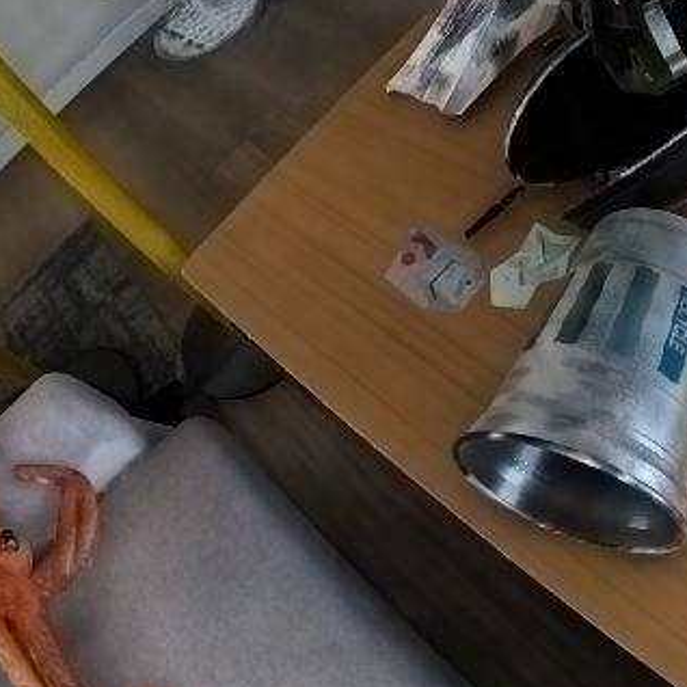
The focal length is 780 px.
which nearer the spot at [9, 89] or the spot at [128, 219] ... The spot at [9, 89].
distance from the spot at [9, 89] to the spot at [433, 640] ... 1107 millimeters.
measured distance the spot at [312, 474] to the spot at [139, 675] ... 584 millimeters.
depth of the spot at [139, 675] ... 966 millimeters.
distance camera to the spot at [312, 474] ... 1471 millimeters.
the spot at [433, 640] depth value ... 1233 millimeters.
